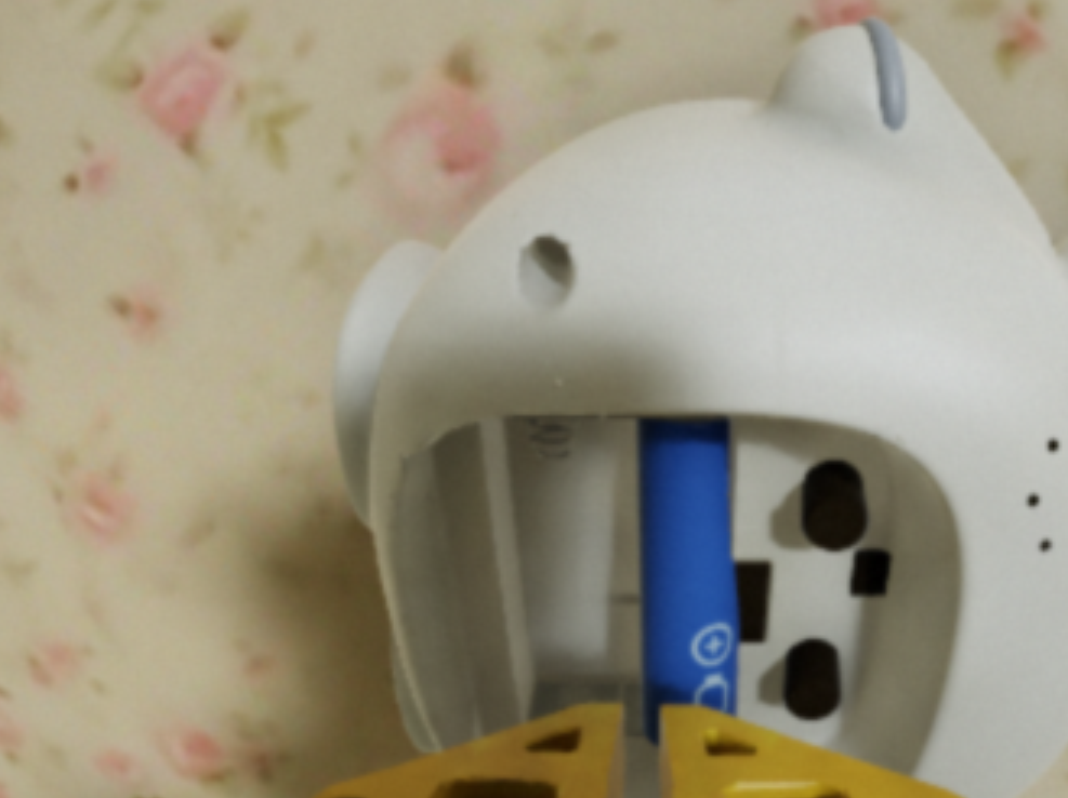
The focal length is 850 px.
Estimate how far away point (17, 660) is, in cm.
20.5
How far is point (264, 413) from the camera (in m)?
0.173
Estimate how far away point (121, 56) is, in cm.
13.5
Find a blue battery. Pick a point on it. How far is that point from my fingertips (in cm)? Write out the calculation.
Where the fingertips would meet: at (638, 735), depth ≈ 9.5 cm
Blue battery: at (683, 562), depth ≈ 10.7 cm
Forward = object depth - fingertip depth = 10.7 - 9.5 = 1.2 cm
Right of the fingertips ≈ 0.6 cm
Down from the fingertips ≈ -1.9 cm
Total distance = √(forward² + right² + down²) = √(1.2² + 0.6² + (-1.9)²) = 2.3 cm
